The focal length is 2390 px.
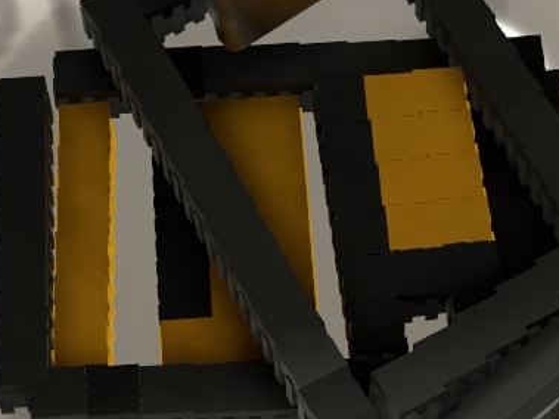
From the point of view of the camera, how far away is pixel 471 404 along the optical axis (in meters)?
0.281

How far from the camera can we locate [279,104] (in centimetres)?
31.1

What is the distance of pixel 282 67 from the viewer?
31.1 centimetres

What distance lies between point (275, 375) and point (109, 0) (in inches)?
2.21

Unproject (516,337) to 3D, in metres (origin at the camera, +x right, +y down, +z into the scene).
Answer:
(0.028, 0.015, 0.283)

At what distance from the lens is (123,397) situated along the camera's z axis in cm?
28.6

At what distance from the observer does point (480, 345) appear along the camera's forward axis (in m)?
0.283

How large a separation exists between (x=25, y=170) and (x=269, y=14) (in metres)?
0.037

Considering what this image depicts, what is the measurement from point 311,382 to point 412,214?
0.100 ft

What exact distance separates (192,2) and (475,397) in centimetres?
6.7

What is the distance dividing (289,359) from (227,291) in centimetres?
2.0

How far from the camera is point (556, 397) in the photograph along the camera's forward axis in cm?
28.3

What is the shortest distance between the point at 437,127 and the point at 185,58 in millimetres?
35

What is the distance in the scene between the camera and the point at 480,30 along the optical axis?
308 mm

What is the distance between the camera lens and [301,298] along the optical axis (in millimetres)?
285

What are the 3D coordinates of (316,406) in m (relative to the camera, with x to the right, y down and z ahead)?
(0.004, 0.023, 0.277)

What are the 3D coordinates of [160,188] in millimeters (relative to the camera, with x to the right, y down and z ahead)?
(-15, -3, 306)

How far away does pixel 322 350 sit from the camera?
0.922 feet

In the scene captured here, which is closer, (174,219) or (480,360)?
(480,360)

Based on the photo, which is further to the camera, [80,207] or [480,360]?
[80,207]
